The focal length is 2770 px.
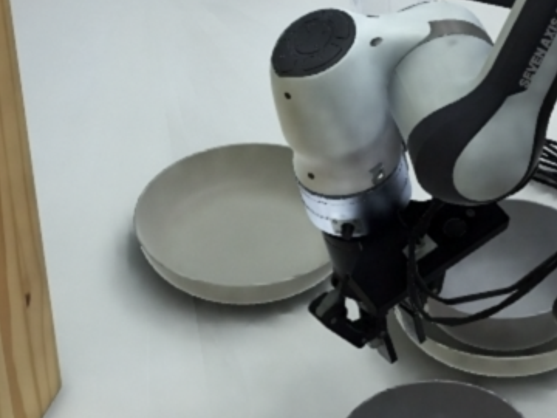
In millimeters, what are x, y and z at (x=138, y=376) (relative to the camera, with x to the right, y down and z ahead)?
(-127, 152, 2513)

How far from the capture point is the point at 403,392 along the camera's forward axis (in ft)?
7.85

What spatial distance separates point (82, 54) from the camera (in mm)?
2904

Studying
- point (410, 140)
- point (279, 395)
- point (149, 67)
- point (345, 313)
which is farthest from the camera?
point (149, 67)

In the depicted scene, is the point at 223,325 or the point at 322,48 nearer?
the point at 322,48

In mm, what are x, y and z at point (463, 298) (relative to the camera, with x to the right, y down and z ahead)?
(140, 67, 2094)

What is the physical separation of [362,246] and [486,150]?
0.575 feet

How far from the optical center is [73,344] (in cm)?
255.2

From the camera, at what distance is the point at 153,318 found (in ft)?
8.45

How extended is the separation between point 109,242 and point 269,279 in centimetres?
17.0

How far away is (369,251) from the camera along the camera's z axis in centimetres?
219.4

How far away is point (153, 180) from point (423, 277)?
21.53 inches

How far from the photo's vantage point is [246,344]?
8.334 feet

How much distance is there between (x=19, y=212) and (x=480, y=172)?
0.45 meters

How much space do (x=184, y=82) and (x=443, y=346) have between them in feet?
1.74

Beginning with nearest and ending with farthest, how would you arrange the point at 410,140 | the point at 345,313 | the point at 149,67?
the point at 410,140 < the point at 345,313 < the point at 149,67

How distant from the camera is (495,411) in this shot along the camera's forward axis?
2.38m

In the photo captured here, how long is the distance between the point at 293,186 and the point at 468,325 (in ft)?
1.01

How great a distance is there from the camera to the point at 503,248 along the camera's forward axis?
2.59 m

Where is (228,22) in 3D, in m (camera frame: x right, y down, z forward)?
(-0.053, -0.197, 2.937)

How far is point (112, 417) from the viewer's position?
247.4 centimetres

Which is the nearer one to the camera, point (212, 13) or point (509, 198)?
point (509, 198)
